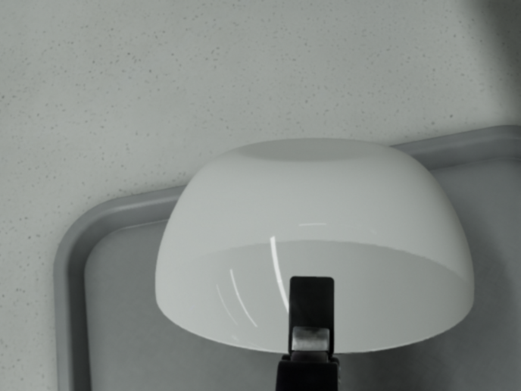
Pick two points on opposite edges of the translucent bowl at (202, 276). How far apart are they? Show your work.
Real size ≈ 17.5 cm
Edges: (159, 246), (468, 246)
Size in pixels = 468 - 159 = 309 px
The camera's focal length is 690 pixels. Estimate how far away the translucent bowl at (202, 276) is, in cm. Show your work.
Distance from the camera = focal length · real size / size in pixels = 690 · 17.5 / 309 = 39.1 cm
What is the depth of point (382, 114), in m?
0.587
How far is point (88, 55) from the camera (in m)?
0.649
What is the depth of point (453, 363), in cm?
48.7
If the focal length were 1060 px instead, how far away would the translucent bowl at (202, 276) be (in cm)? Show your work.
Distance from the camera = focal length · real size / size in pixels = 1060 · 17.5 / 309 = 60.0 cm
